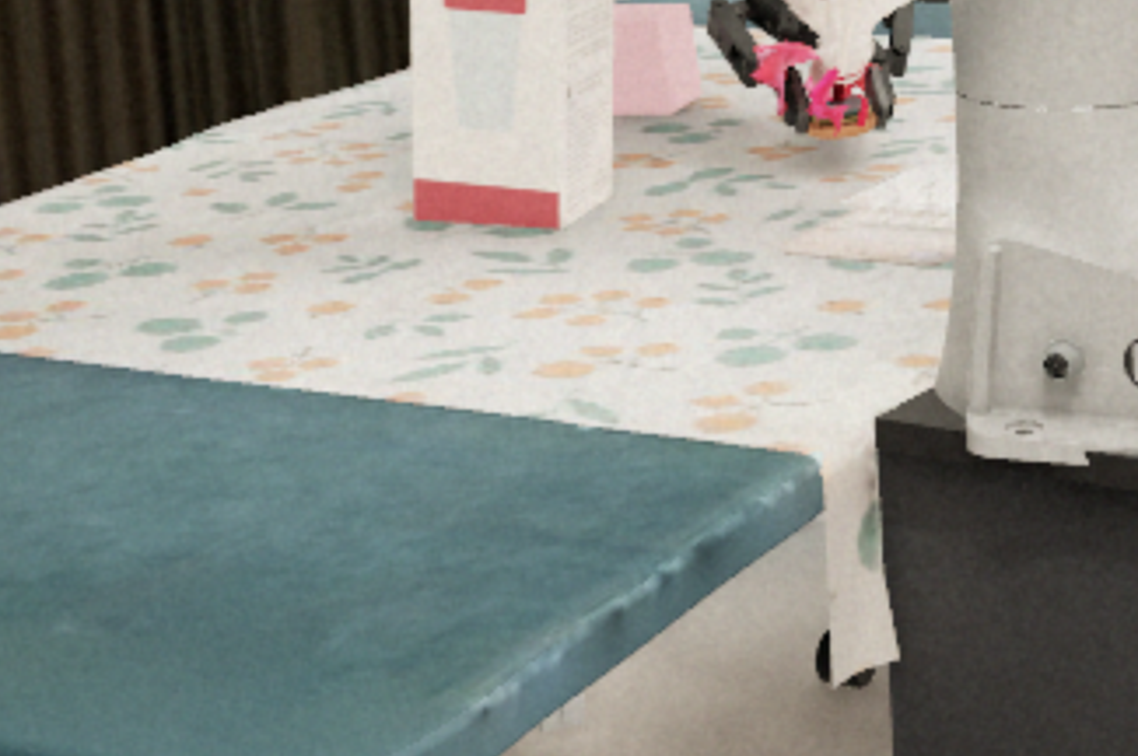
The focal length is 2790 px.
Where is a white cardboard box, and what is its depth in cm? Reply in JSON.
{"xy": [495, 120], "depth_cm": 159.6}
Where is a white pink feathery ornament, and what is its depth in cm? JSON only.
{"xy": [838, 26], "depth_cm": 170.0}
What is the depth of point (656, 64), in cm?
189.1
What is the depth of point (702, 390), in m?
1.29
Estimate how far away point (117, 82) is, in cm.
225.5
